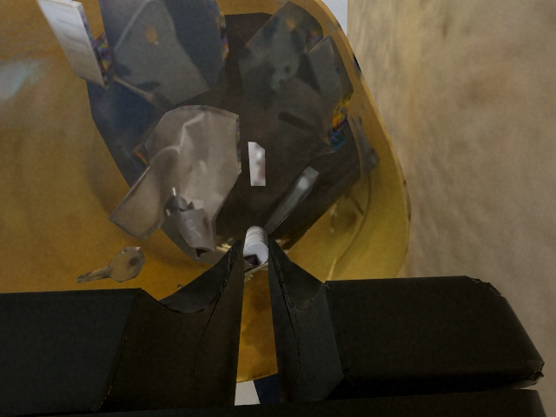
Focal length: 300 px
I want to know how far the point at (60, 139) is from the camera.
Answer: approximately 21.7 centimetres
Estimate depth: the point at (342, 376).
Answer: approximately 2.7 centimetres
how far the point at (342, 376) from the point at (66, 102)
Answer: approximately 25.4 centimetres
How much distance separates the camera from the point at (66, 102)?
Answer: approximately 20.8 centimetres
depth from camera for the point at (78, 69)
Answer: approximately 15.2 centimetres
